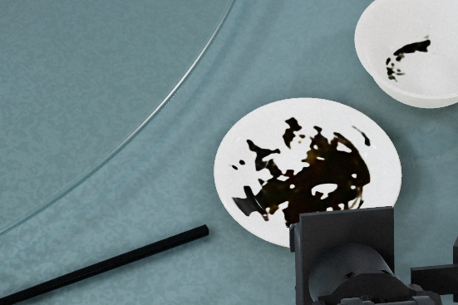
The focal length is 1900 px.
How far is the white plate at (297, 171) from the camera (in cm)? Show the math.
Physical span ≈ 14.2 cm
Opposite edges: (220, 198), (385, 133)
Span in the image = sqrt((385 - 220)^2 + (198 - 133)^2) = 177 px
Distance = focal length * physical span / span in the image = 1900 * 14.2 / 177 = 152.4 cm
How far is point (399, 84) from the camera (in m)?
1.524
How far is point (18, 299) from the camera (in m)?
1.427
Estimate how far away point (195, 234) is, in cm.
145.0
